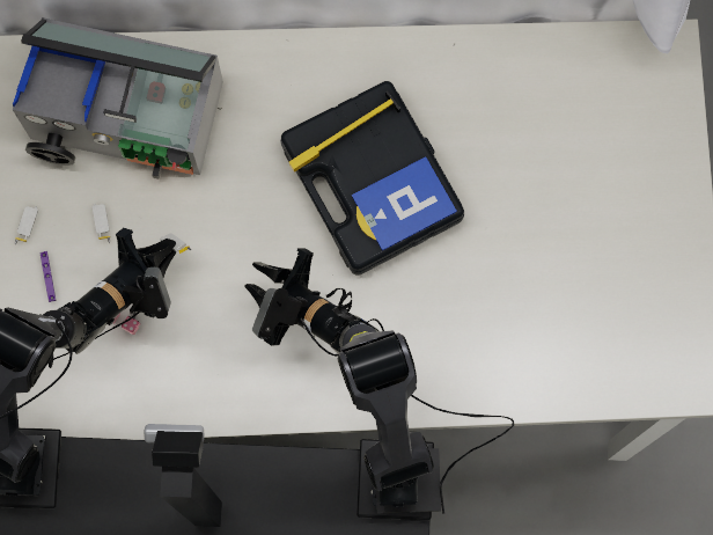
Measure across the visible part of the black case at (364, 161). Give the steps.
True span ≈ 27.1 cm
Endpoints: (335, 106), (410, 248)
Apparent span = √((410 − 335)² + (248 − 106)²) = 161 px
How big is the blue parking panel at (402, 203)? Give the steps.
True span ≈ 15.2 cm
Endpoints: (360, 226), (441, 184)
Apparent span = √((441 − 360)² + (226 − 184)²) = 91 px
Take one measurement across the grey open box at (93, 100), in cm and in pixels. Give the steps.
True span ≈ 31.4 cm
Endpoints: (18, 84), (212, 126)
Apparent span = √((212 − 18)² + (126 − 84)²) = 198 px
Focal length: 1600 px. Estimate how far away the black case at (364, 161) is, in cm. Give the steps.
Distance from the camera = focal length × true span / apparent span = 1600 × 27.1 / 161 = 269.3 cm
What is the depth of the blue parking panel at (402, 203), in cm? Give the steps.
Distance from the camera = focal length × true span / apparent span = 1600 × 15.2 / 91 = 267.3 cm
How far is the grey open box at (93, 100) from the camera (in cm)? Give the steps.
Distance from the camera = focal length × true span / apparent span = 1600 × 31.4 / 198 = 253.7 cm
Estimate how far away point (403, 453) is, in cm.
236.5
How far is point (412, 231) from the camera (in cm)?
264.0
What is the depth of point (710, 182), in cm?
276.1
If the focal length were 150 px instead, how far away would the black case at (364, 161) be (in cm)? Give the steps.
Distance from the camera = focal length × true span / apparent span = 150 × 27.1 / 161 = 25.2 cm
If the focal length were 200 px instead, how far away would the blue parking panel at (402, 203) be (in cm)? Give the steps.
Distance from the camera = focal length × true span / apparent span = 200 × 15.2 / 91 = 33.4 cm
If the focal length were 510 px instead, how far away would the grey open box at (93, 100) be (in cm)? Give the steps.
Distance from the camera = focal length × true span / apparent span = 510 × 31.4 / 198 = 80.9 cm
